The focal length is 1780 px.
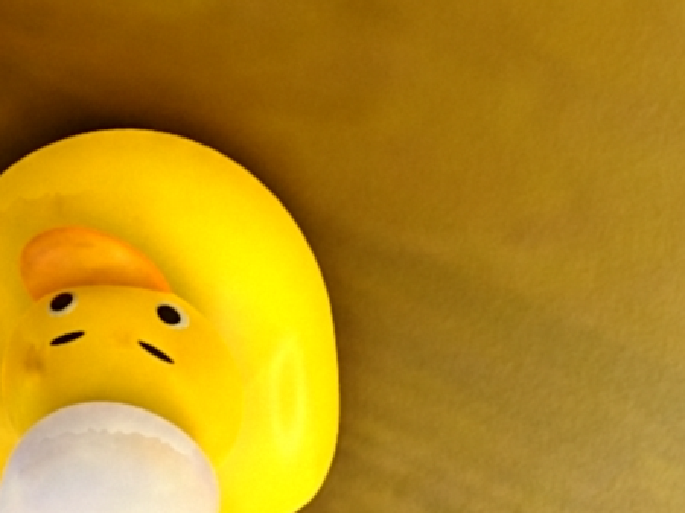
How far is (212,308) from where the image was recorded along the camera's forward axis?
0.694 ft

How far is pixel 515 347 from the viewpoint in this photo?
9.59 inches

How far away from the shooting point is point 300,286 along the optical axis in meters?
0.218

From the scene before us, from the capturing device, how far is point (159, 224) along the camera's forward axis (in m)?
0.211

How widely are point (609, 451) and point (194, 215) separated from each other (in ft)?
0.239

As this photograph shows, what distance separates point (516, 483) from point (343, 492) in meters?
0.024

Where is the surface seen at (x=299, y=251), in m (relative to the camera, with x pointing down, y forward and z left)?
(-0.001, 0.219, 0.005)

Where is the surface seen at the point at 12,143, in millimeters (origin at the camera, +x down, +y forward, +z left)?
(-15, 235, 43)

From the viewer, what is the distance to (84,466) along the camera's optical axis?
178 mm

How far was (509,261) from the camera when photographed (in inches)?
9.46

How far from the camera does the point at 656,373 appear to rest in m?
0.245

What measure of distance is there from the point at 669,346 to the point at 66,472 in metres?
0.098

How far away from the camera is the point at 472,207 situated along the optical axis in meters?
0.238

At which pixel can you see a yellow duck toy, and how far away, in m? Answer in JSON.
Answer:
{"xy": [154, 413], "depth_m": 0.188}
